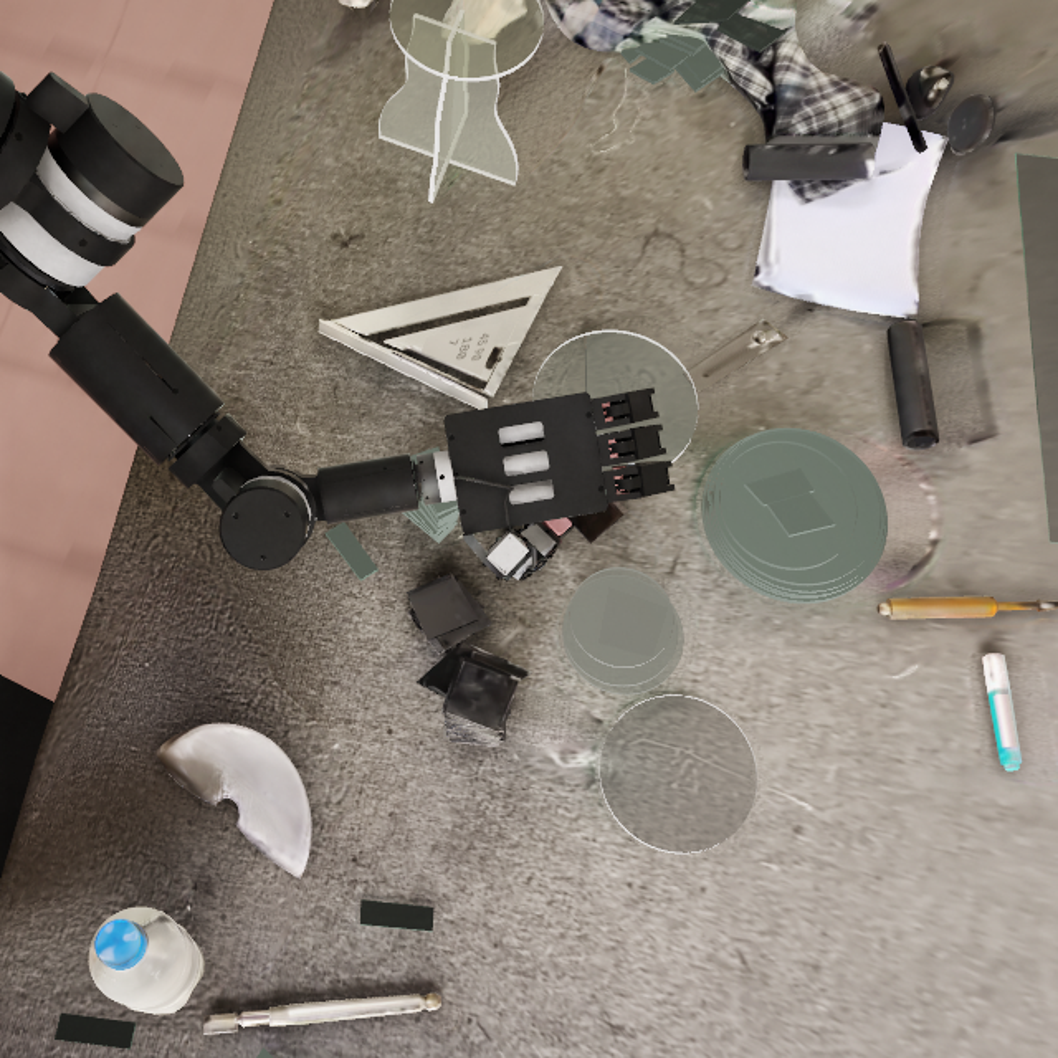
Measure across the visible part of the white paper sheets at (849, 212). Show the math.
Actual size ≈ 17.0 cm
Edge pixels: (769, 199), (920, 225)
Apparent size = sqrt((920 - 769)^2 + (225 - 199)^2) = 153 px
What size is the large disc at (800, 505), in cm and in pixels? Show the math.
Actual size ≈ 13.7 cm
Edge pixels: (719, 505), (857, 505)
Apparent size = 857 - 719 = 138 px
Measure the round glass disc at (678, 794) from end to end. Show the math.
Actual size ≈ 14.4 cm
Edge pixels: (678, 696), (678, 852)
Apparent size = 852 - 696 = 156 px
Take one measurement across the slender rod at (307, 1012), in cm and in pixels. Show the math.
Actual size ≈ 19.7 cm
Edge pixels: (203, 1024), (441, 998)
Apparent size = sqrt((441 - 203)^2 + (1024 - 998)^2) = 239 px
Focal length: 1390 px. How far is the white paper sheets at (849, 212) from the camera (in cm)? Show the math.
Distance from the camera = focal length * actual size / apparent size = 1390 * 17.0 / 153 = 154.4 cm
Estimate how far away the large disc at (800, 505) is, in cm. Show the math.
Distance from the camera = focal length * actual size / apparent size = 1390 * 13.7 / 138 = 138.0 cm
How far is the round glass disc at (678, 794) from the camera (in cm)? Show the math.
Distance from the camera = focal length * actual size / apparent size = 1390 * 14.4 / 156 = 128.3 cm
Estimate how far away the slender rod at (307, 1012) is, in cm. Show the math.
Distance from the camera = focal length * actual size / apparent size = 1390 * 19.7 / 239 = 114.6 cm
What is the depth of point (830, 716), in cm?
131.5
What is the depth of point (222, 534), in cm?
111.3
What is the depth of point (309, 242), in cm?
146.8
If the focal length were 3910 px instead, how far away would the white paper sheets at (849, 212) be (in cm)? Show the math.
Distance from the camera = focal length * actual size / apparent size = 3910 * 17.0 / 153 = 434.4 cm
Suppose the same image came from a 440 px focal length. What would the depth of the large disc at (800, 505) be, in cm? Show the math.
Distance from the camera = focal length * actual size / apparent size = 440 * 13.7 / 138 = 43.7 cm
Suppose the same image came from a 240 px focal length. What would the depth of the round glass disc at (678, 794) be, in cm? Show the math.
Distance from the camera = focal length * actual size / apparent size = 240 * 14.4 / 156 = 22.2 cm
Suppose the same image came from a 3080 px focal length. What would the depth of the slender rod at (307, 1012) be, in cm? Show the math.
Distance from the camera = focal length * actual size / apparent size = 3080 * 19.7 / 239 = 253.9 cm
